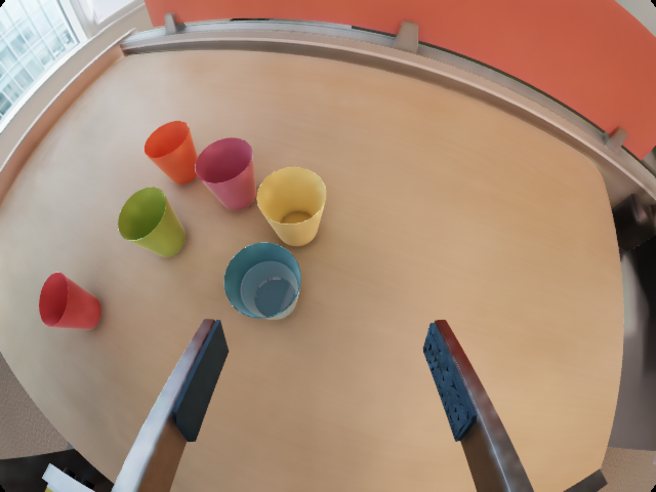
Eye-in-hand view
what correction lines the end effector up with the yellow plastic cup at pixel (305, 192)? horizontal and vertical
Left 2.6 cm; up 1.5 cm.
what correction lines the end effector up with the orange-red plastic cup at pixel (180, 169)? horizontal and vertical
Left 21.6 cm; up 5.0 cm.
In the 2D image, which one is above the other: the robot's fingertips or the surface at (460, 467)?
The robot's fingertips.
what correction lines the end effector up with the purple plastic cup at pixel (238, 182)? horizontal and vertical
Left 10.6 cm; up 3.3 cm.
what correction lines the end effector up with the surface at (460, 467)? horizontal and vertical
Right 16.9 cm; down 26.5 cm.
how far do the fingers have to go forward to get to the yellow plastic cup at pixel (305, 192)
About 24.7 cm.
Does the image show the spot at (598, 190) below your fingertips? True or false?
False.
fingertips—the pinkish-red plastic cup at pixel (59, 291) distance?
About 41.8 cm.
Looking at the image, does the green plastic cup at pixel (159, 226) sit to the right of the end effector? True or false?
False.
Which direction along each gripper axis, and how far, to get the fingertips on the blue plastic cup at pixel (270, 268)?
Left 6.2 cm; down 5.2 cm; forward 17.3 cm.
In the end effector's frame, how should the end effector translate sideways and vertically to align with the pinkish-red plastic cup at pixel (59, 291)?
Left 39.0 cm; down 8.0 cm.
